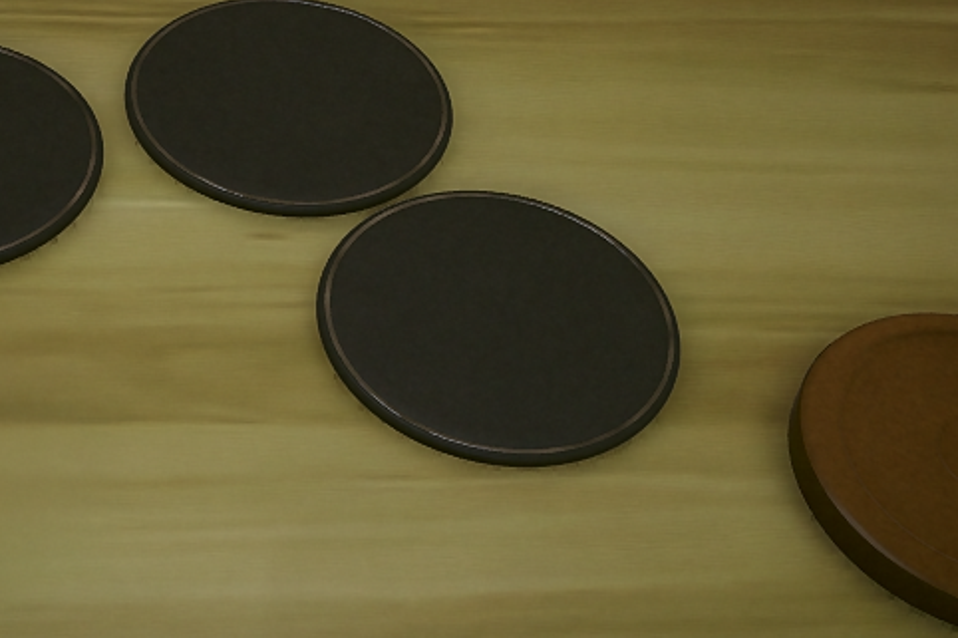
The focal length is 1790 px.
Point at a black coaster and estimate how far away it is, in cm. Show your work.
Pixel: (344, 116)
Edge pixels: (125, 90), (452, 123)
Span in pixels = √((452 − 125)² + (123 − 90)²) = 329 px
Real span ≈ 11.0 cm
Distance = focal length × real span / span in pixels = 1790 × 11.0 / 329 = 59.8 cm
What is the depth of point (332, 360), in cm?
52.4
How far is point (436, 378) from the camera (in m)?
0.521
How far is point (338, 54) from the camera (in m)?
0.622
